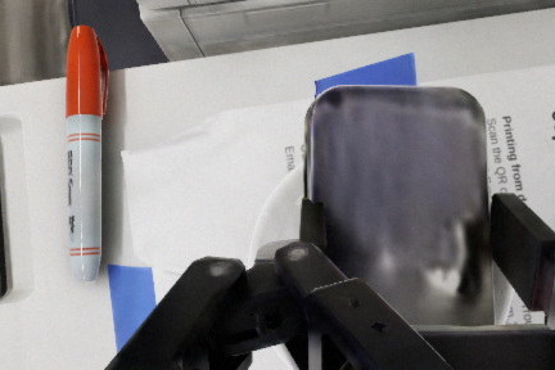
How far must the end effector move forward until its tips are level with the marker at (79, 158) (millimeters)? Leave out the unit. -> 93
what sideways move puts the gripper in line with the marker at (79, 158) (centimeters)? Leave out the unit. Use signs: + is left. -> 15.2
